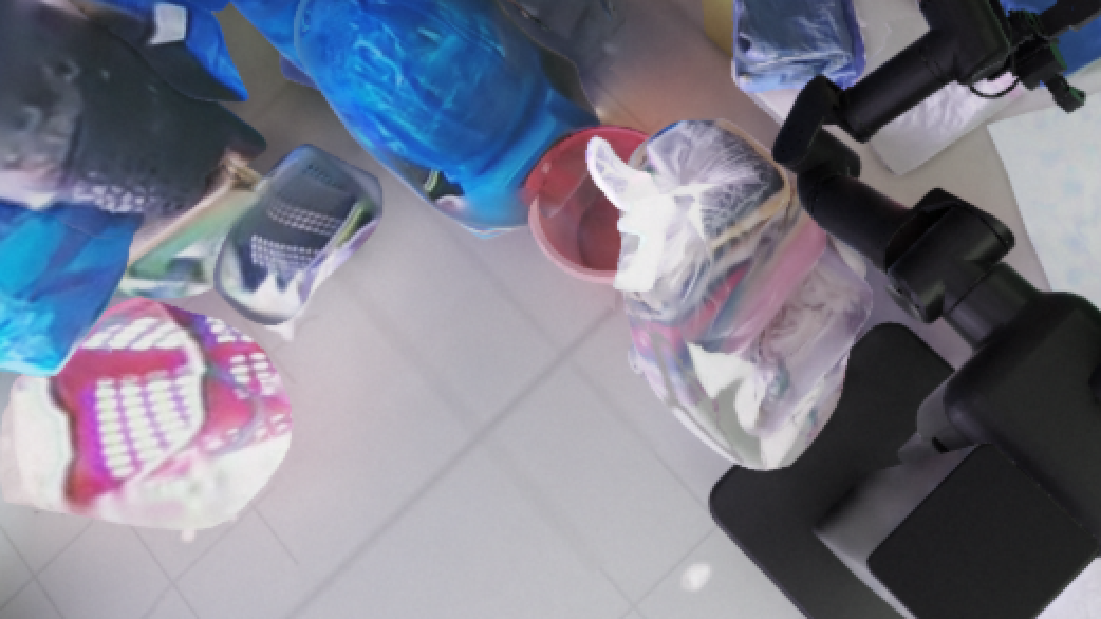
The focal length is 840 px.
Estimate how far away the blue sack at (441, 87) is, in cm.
193.2
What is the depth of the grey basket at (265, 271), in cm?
217.0
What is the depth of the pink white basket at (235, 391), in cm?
215.8
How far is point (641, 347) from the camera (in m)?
1.448
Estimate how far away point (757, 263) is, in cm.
147.8
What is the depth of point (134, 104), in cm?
187.9
